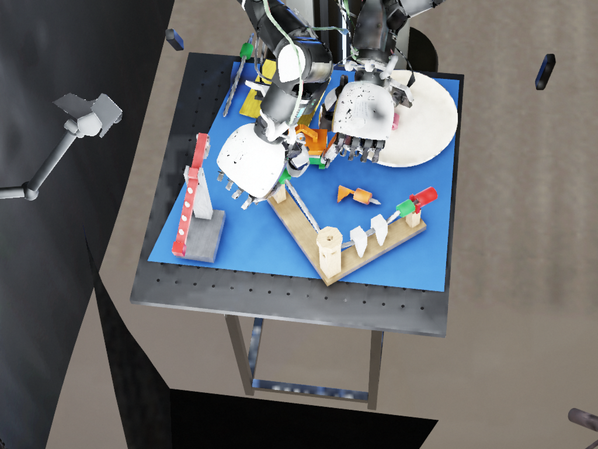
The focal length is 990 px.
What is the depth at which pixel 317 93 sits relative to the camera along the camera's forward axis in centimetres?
138.4

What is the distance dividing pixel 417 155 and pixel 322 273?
276 millimetres

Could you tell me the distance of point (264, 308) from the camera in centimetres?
154.8

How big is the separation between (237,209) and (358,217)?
0.656 ft

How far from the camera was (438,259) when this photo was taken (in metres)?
1.58

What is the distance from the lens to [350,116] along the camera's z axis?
5.013 feet

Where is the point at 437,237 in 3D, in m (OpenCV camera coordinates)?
(0.222, 0.021, 1.596)

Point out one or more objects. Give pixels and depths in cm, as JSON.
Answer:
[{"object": "grey u-shaped block", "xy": [383, 230], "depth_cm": 152.5}, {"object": "bent rod", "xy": [402, 209], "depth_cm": 152.5}, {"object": "red cylinder", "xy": [428, 193], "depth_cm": 153.6}, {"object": "steelyard", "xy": [191, 231], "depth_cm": 159.7}, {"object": "green-handled rod", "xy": [244, 51], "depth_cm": 177.5}, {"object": "orange toy", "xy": [358, 197], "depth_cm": 162.0}]

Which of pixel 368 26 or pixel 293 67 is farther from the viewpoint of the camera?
pixel 368 26

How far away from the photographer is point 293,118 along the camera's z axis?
1360mm

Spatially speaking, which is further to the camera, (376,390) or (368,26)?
(376,390)

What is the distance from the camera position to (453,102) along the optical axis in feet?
5.54

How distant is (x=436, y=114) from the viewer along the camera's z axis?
5.599 feet

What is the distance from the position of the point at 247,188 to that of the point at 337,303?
0.811 feet

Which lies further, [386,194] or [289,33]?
[386,194]

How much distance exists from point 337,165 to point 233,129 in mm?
195

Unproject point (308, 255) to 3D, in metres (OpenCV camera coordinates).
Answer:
(0.015, 0.050, 1.572)

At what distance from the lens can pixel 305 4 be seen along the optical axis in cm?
211.2
